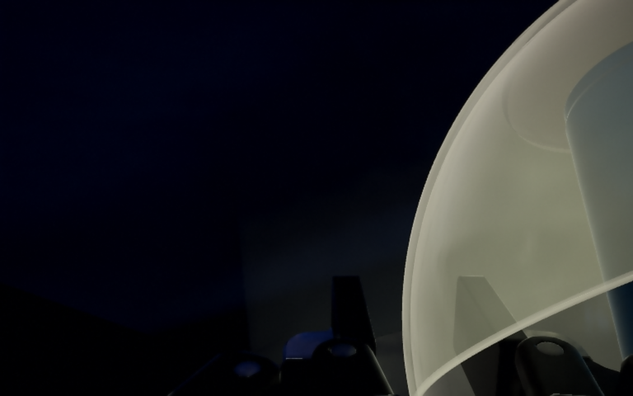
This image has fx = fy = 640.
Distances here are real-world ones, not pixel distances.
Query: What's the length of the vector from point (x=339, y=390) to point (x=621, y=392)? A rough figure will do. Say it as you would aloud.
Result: Five centimetres.
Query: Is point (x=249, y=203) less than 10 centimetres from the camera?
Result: No.
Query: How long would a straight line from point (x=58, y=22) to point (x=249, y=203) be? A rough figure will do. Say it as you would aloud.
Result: Ten centimetres.
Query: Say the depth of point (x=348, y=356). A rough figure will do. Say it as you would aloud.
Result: Twelve centimetres.
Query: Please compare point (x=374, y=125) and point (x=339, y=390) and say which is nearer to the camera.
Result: Point (x=339, y=390).
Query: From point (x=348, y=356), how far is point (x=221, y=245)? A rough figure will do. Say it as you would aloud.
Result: Fifteen centimetres.
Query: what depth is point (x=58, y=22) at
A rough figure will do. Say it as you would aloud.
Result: Fifteen centimetres.
